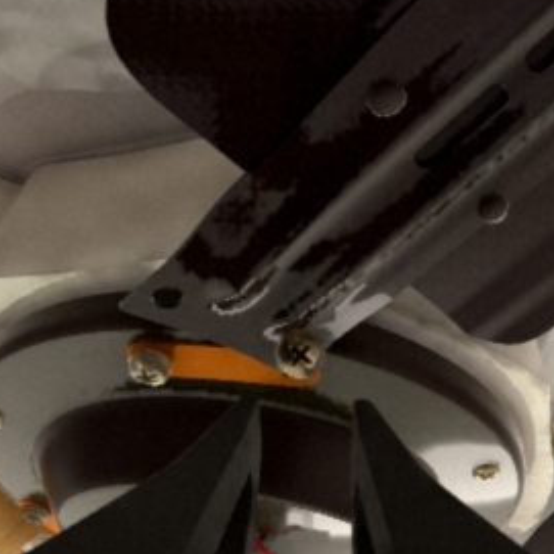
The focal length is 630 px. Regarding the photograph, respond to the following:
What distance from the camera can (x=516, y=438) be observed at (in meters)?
0.164

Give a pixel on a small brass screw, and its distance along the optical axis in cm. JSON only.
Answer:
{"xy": [295, 362], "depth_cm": 12.3}

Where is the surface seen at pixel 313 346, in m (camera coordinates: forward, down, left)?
(0.123, 0.014, -0.007)

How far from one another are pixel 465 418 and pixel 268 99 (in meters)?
0.098

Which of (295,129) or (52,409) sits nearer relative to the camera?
(295,129)

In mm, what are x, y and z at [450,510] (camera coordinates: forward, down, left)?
(69, 28, -20)

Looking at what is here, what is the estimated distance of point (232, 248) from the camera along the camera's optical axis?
0.109m

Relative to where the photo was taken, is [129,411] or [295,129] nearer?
[295,129]

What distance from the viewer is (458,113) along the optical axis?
96 millimetres

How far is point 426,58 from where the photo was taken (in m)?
0.087

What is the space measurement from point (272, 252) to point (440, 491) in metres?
0.051

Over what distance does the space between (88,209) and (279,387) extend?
2.72 inches

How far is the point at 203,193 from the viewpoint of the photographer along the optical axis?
154mm

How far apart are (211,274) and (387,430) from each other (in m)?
0.041

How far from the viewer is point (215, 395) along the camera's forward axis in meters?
0.153

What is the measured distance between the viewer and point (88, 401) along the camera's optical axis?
16.2 cm

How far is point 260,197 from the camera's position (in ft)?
0.337
